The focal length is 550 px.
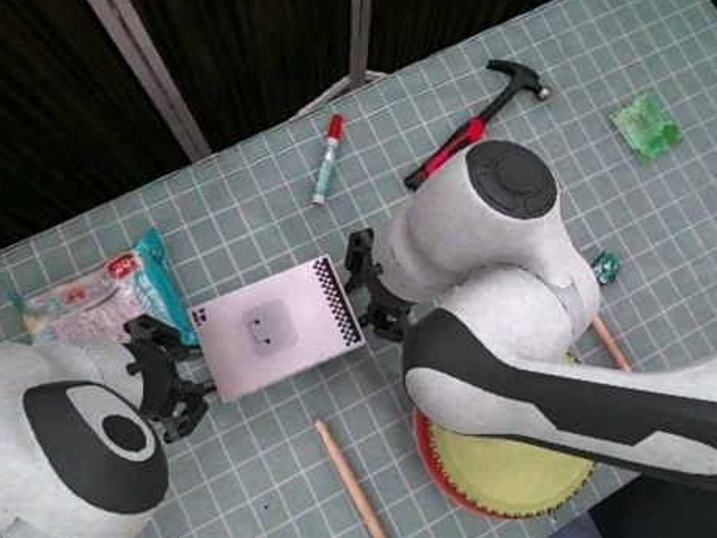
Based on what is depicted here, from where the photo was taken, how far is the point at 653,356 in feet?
2.552

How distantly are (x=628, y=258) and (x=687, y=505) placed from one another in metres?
0.429

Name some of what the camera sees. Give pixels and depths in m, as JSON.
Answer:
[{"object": "green small packet", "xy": [647, 131], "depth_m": 0.849}, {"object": "wooden drumstick", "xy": [341, 467], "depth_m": 0.721}]

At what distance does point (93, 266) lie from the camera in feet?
2.585

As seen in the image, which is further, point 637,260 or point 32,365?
point 637,260

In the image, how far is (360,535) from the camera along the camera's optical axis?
71.6 cm

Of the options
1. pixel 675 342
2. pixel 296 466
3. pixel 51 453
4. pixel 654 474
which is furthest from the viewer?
pixel 675 342

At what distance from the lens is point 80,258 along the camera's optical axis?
31.10 inches

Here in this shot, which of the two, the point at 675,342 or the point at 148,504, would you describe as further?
the point at 675,342

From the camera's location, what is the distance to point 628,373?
11.93 inches

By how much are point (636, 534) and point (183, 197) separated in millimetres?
912

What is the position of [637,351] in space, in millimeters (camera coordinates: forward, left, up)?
(779, -409, -121)

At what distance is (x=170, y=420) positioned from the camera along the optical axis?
55.9 cm

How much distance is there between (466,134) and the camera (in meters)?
0.821

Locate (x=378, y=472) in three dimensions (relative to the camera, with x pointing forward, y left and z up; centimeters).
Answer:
(73.4, -2.7, -27.2)

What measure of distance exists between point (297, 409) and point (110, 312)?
26.8 cm

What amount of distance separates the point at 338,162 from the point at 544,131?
0.326 meters

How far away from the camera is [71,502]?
1.100 feet
